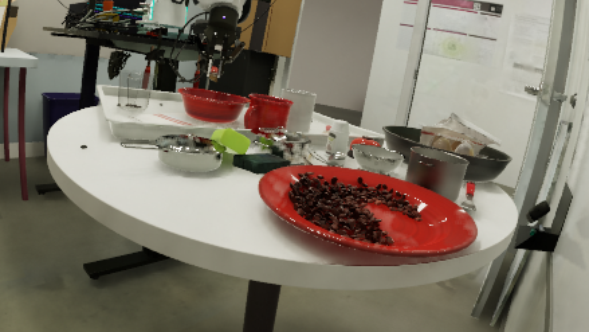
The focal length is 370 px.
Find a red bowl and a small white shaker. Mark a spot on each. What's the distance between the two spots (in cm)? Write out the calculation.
Red bowl: at (228, 108), depth ≈ 74.0 cm
Small white shaker: at (340, 143), depth ≈ 68.8 cm
Difference in the image plane ≈ 23.5 cm
Depth difference = 74.0 - 68.8 = 5.2 cm
Total distance = √(difference in the image plane² + depth difference²) = √(23.5² + 5.2²) = 24.1 cm
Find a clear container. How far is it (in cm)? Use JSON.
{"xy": [133, 93], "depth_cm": 68.9}
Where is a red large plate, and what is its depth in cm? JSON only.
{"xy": [452, 222], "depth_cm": 40.6}
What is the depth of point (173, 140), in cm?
46.9
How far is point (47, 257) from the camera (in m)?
1.145
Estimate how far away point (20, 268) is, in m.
1.014
